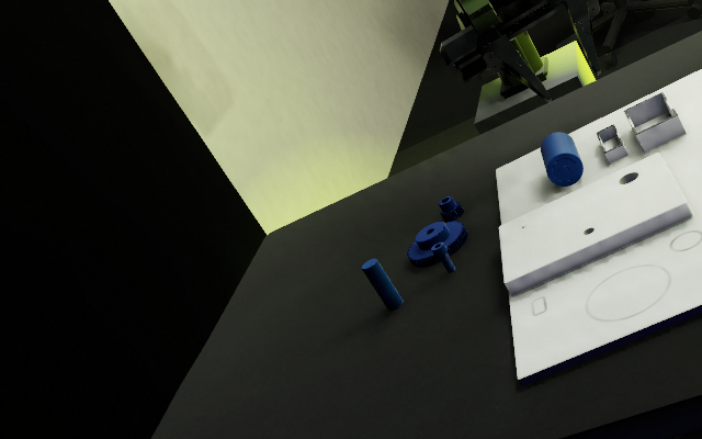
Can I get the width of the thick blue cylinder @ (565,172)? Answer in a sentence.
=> The thick blue cylinder @ (565,172) is approximately 0.032 m in width.
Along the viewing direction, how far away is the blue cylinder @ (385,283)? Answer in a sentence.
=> Seen from the camera, the blue cylinder @ (385,283) lies at a depth of 0.830 m.
